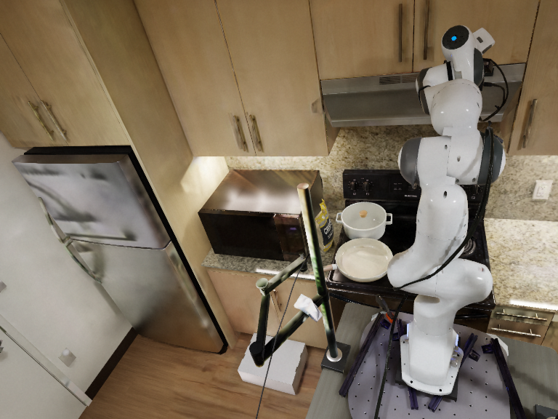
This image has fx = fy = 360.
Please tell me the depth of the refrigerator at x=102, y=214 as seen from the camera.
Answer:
Around 6.3 feet
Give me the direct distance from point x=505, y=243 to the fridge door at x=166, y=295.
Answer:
Around 6.5 feet
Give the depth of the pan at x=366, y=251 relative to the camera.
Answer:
Around 6.3 feet
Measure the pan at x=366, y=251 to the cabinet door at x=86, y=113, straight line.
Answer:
Around 5.0 feet
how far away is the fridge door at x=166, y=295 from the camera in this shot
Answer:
Around 7.4 feet
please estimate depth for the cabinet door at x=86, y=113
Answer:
Around 5.4 feet
